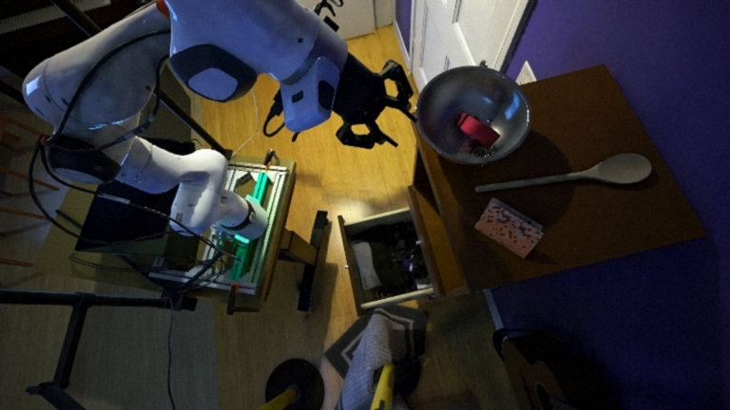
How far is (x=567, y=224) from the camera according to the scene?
21.92 inches

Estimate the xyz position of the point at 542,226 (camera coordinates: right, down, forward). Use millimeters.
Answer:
(309, 37, 559)

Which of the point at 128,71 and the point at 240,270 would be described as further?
the point at 240,270

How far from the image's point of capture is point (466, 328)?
187.0cm

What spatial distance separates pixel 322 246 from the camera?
211.5 centimetres

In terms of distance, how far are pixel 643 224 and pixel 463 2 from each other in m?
1.14

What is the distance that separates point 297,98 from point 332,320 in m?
1.79

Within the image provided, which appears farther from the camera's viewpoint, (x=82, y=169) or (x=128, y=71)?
(x=82, y=169)

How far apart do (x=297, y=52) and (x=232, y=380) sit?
2.10 meters

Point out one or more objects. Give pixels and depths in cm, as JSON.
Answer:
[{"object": "acoustic guitar", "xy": [528, 357], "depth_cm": 110.0}, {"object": "silver metal bowl", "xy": [515, 121], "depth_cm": 58.4}, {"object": "pouch", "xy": [377, 271], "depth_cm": 116.5}, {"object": "cabinet drawer", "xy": [422, 231], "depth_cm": 97.3}]

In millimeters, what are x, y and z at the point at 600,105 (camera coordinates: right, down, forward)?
(455, -192, 621)

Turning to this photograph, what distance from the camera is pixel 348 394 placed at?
5.540 feet

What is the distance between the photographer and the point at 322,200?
2219 millimetres

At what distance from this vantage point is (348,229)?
3.947ft

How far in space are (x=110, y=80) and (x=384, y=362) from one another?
160.3 cm

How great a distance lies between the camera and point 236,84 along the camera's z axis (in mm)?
369

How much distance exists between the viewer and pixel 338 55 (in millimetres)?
371

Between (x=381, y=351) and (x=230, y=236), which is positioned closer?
(x=230, y=236)
